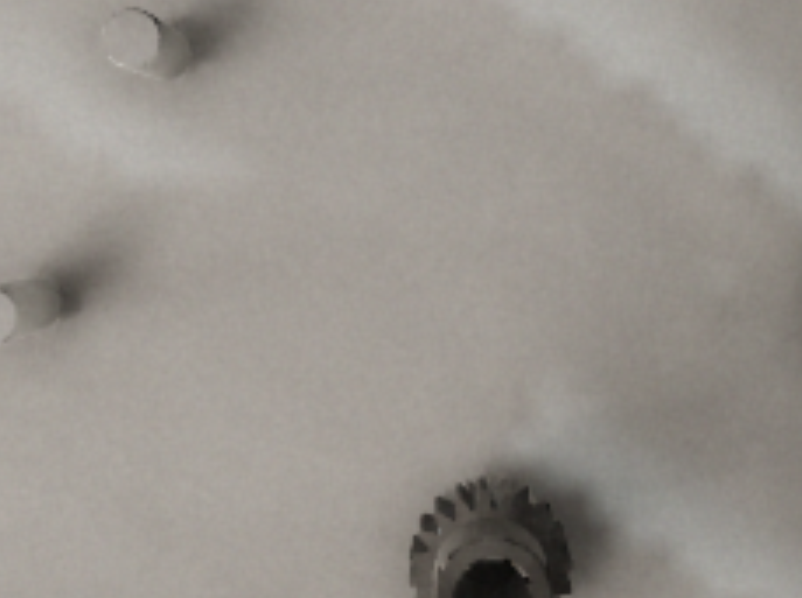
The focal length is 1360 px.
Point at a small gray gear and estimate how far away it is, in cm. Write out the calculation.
Location: (471, 522)
Edge pixels: (410, 564), (573, 564)
Apparent size = 573 - 410 = 163 px
True size ≈ 2.2 cm
Depth = focal length × true size / apparent size = 1360 × 2.2 / 163 = 18.4 cm
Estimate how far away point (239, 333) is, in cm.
19.2
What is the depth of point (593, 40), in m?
0.19
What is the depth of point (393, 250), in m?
0.19
